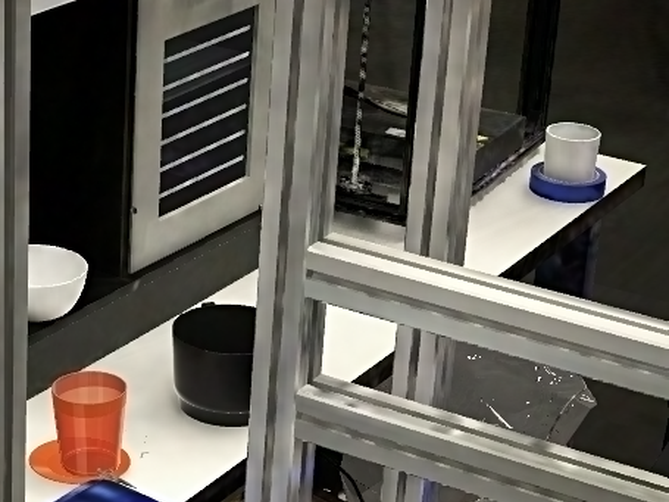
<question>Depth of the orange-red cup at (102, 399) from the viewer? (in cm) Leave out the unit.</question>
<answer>223</answer>
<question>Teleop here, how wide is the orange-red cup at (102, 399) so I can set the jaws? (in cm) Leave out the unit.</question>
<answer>7</answer>
